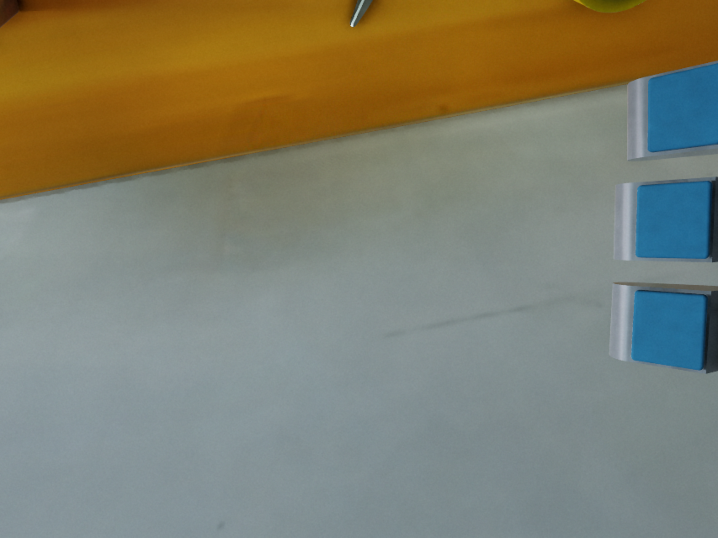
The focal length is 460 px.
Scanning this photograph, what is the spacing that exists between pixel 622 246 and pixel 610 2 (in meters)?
0.332

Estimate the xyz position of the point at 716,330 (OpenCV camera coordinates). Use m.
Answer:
(0.104, 0.018, 0.131)

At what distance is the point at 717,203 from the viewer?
127 mm

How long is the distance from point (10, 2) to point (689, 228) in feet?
1.432

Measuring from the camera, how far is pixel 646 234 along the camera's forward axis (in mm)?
136

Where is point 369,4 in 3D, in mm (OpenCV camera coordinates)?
(9, -215, 373)

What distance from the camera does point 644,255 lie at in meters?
0.137

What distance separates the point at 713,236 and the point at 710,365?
0.037 meters

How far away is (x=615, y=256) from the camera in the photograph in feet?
0.481

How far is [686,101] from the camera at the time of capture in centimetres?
13.0

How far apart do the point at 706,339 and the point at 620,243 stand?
0.118 ft

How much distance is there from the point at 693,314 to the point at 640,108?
0.212ft

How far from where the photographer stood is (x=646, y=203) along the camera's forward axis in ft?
0.444

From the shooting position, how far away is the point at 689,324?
130mm

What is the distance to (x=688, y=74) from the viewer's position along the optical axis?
129mm

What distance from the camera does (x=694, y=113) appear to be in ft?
0.423

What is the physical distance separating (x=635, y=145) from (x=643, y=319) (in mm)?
55

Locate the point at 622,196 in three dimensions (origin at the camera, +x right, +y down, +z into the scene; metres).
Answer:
(0.083, -0.023, 0.143)
